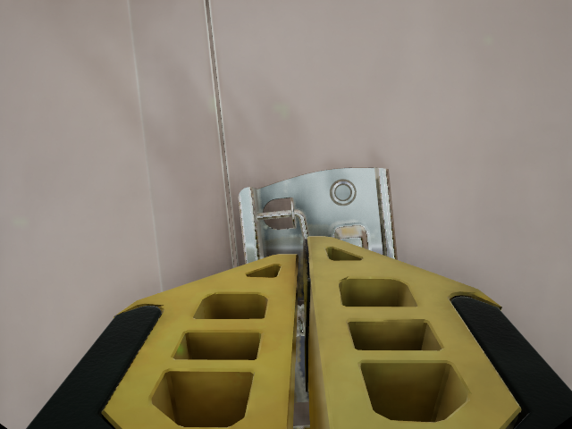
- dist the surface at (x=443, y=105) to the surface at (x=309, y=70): 3.2cm
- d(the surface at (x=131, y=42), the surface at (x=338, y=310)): 8.6cm
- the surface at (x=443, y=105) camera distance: 12.6cm
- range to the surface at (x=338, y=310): 7.3cm
